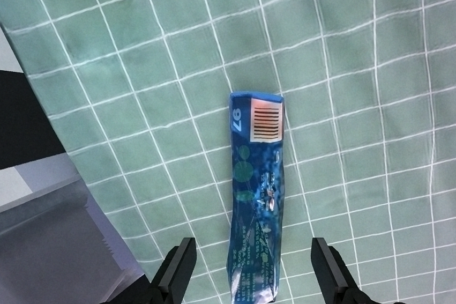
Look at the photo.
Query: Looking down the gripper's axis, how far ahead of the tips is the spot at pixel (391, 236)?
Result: It's 0.078 metres.
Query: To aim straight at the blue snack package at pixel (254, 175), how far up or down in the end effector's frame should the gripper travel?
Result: Target offset 0.037 metres up.
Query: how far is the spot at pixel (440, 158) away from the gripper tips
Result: The gap is 0.220 metres.
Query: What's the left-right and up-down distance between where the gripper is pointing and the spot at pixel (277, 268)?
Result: Roughly 0.023 metres right and 0.060 metres down.
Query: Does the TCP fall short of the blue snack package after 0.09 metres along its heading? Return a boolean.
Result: false
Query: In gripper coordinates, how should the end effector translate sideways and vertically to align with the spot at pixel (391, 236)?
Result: It's 0.171 metres right and 0.061 metres down.
